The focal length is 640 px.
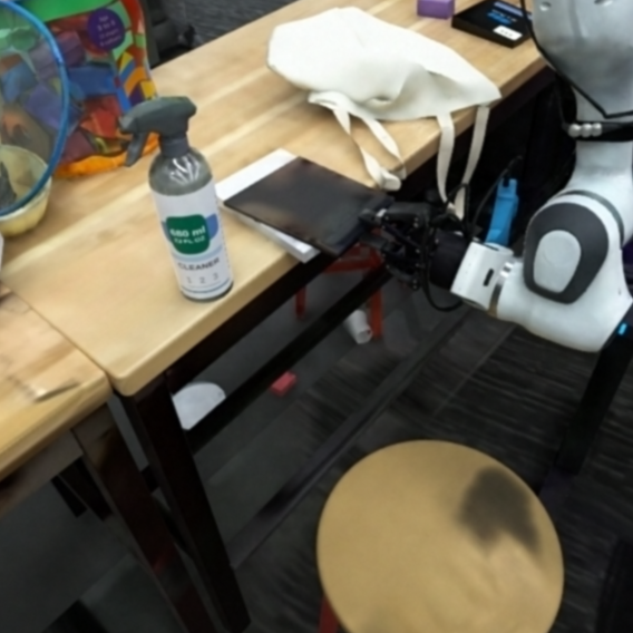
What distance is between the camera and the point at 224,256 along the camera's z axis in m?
0.79

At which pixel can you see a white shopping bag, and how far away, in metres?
[376, 87], 1.057 metres

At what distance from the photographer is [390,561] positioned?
899 millimetres

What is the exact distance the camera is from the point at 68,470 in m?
1.40

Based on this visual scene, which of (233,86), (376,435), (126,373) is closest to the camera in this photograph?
(126,373)

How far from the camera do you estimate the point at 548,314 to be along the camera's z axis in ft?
2.35

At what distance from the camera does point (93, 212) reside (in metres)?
0.96

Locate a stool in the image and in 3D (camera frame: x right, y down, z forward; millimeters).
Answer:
[418,572], at (140, 348, 887)

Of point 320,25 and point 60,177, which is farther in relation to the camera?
point 320,25

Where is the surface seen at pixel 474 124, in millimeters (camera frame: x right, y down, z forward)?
(299, -364, 1189)

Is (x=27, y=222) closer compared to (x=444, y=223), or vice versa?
(x=27, y=222)

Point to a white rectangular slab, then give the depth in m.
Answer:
[288, 244], 0.866 m

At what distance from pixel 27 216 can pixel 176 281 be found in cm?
24.5

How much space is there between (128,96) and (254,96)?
26.3cm

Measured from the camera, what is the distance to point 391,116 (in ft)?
3.60

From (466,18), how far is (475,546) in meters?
1.05

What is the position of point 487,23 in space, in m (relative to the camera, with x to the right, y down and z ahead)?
(0.359, -0.613, 1.306)

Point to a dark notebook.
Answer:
[302, 188]

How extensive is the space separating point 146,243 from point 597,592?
52.10 inches

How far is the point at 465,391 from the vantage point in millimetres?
1934

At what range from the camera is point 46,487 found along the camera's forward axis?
5.846ft
